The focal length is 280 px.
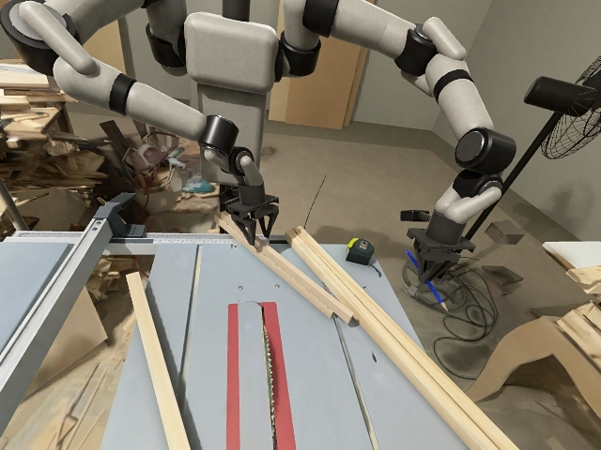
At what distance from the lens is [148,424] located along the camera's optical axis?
0.41 m

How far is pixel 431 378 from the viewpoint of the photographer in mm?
516

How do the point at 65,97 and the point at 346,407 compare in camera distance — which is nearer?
the point at 346,407

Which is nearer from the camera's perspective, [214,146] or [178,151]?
[214,146]

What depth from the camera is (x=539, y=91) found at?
1248mm

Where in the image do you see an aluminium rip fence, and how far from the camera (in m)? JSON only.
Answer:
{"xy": [25, 366], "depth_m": 0.407}

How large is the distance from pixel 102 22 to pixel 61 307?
49.5cm

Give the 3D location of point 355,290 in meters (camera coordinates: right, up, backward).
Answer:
(0.127, -0.151, -0.651)

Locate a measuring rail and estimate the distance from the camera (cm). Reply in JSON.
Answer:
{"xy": [149, 241], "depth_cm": 68.9}

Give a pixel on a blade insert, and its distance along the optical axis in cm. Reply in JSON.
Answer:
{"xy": [248, 346], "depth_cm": 52.5}

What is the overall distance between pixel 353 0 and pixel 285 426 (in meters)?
0.77

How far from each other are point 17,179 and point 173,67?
835 millimetres

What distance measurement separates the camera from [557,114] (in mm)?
1287

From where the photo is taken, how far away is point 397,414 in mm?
480

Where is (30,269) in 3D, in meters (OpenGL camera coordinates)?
(-0.544, -0.090, -0.567)

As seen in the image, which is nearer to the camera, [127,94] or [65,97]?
[127,94]

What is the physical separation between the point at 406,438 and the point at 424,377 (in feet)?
0.35

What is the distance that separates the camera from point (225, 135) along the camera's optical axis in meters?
0.51

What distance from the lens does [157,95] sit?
470 millimetres

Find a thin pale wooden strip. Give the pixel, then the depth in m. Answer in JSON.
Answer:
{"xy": [263, 246], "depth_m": 0.672}

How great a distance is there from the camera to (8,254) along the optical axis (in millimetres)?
585
